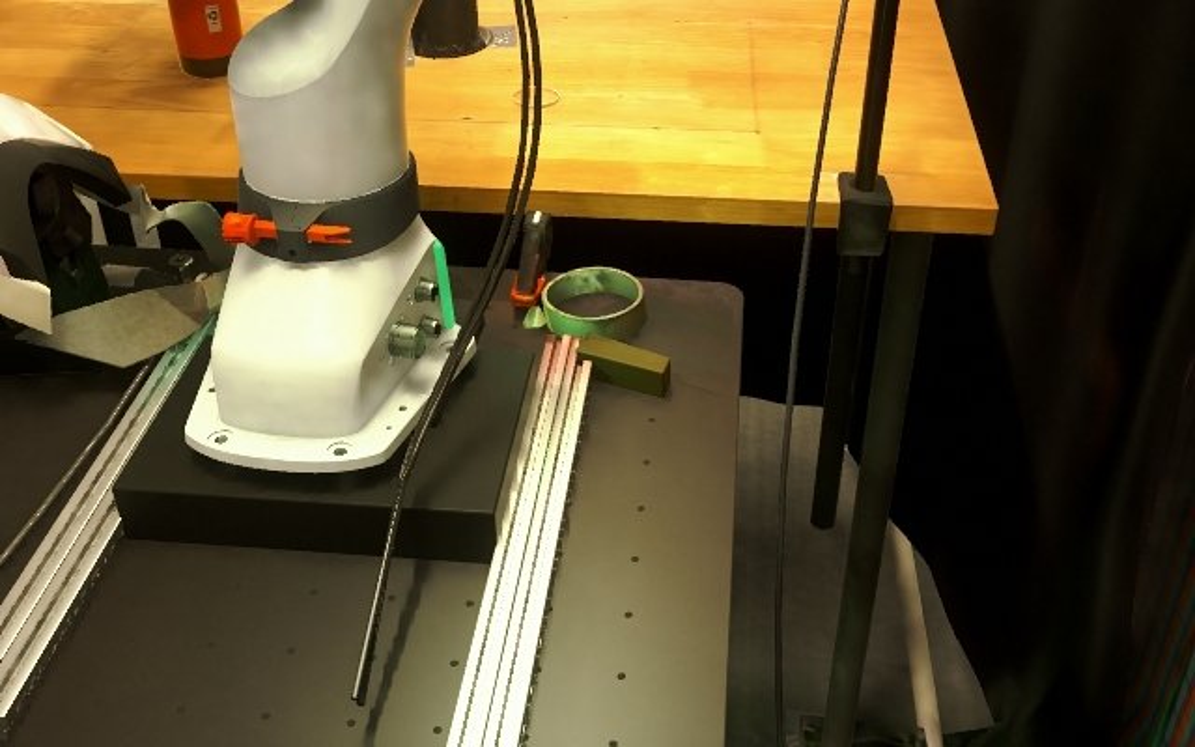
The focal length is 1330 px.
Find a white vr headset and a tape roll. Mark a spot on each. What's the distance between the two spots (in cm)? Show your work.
White vr headset: pixel (62, 170), depth ≈ 101.8 cm
Tape roll: pixel (618, 327), depth ≈ 106.3 cm
Difference across the image ≈ 44.3 cm
Depth difference = 106.3 - 101.8 = 4.5 cm
Straight-line distance = sqrt(difference across the image^2 + depth difference^2) = sqrt(44.3^2 + 4.5^2) = 44.5 cm
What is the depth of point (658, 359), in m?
1.006
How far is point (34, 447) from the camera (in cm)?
96.4
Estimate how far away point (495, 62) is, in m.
1.498
